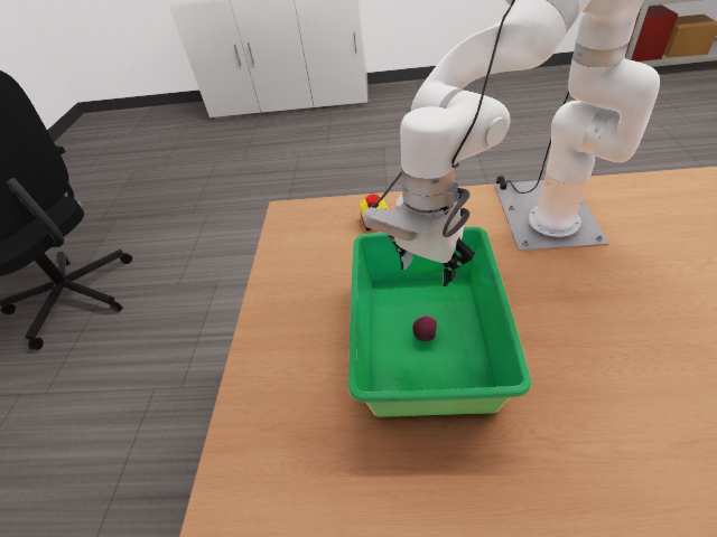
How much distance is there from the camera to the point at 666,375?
803mm

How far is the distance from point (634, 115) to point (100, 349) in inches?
84.63

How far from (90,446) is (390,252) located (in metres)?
1.446

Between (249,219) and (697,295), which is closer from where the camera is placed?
(697,295)

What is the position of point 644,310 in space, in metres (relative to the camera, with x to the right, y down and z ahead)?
(0.611, 0.090, 0.910)

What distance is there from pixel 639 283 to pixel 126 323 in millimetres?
2065

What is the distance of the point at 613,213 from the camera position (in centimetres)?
113.6

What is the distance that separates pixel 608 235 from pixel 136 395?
179.5 cm

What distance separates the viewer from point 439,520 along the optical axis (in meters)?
0.674

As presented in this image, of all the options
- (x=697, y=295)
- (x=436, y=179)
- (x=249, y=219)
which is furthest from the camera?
(x=249, y=219)

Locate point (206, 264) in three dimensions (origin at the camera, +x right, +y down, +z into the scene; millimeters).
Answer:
(-812, -21, 2282)

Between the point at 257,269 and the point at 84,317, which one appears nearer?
the point at 257,269

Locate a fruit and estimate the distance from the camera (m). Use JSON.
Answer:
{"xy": [420, 329], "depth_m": 0.873}

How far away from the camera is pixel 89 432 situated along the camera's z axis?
166.0 cm

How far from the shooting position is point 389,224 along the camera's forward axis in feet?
2.077

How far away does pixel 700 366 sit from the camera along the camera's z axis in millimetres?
809

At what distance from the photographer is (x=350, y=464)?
0.749 m

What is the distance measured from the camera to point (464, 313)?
37.18 inches
